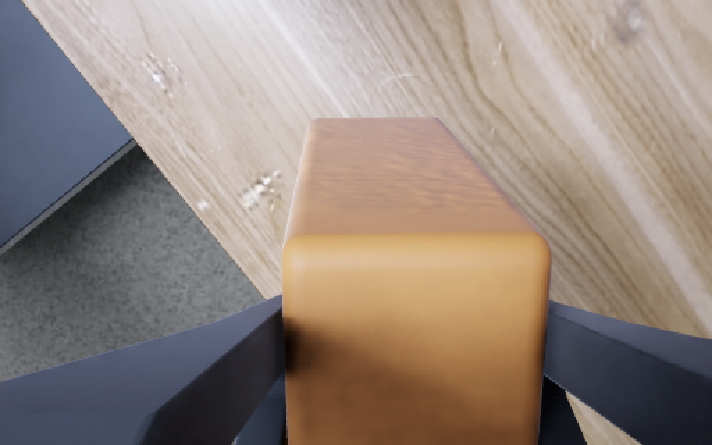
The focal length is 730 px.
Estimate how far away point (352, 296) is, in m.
0.10
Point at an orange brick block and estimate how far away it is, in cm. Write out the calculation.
Pixel: (410, 288)
Edge pixels: (282, 280), (550, 280)
Size in the image = 550 − 282 = 268 px
True size ≈ 3.6 cm
Distance = focal length × true size / size in the image = 730 × 3.6 / 268 = 9.8 cm
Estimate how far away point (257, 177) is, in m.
0.44
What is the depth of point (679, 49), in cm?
40.8
